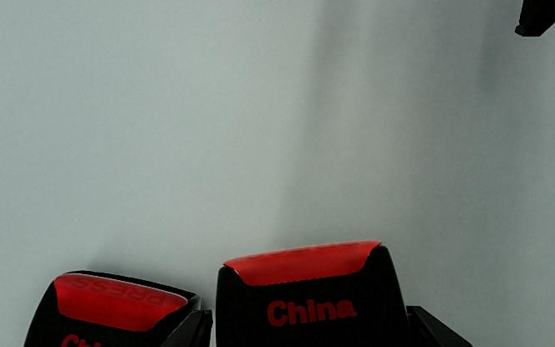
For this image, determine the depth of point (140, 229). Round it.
16 cm.
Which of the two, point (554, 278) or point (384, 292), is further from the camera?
Point (554, 278).
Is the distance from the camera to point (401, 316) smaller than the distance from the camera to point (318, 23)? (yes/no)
Yes.
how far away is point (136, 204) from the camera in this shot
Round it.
16 cm.
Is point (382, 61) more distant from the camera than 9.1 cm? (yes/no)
Yes.
